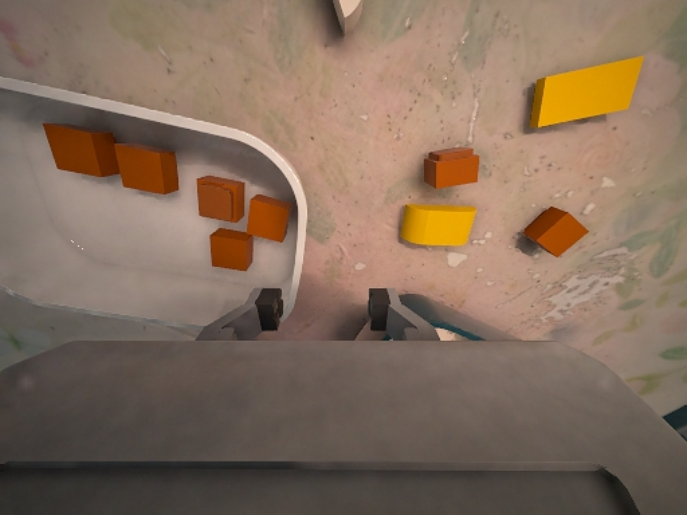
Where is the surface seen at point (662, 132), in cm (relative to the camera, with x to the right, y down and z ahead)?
(26.2, -10.3, 19.8)

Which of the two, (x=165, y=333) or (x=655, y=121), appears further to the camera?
(x=165, y=333)

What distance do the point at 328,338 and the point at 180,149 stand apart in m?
0.248

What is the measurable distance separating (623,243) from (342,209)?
0.286m

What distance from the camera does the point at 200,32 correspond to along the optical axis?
16.8 cm

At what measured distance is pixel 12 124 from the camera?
182 millimetres

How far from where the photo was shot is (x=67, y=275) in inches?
8.61

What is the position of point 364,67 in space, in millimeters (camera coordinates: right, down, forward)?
(15, -140, 178)

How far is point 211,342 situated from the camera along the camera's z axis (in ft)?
0.290

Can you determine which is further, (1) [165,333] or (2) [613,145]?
(1) [165,333]

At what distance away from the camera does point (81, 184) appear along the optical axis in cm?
21.3

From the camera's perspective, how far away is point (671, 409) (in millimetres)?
377

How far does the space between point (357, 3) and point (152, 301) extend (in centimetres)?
27.0

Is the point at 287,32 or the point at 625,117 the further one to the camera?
the point at 625,117

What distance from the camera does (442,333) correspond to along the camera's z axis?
26.5 centimetres

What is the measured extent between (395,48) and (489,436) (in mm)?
225

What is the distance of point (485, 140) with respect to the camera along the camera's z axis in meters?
0.200
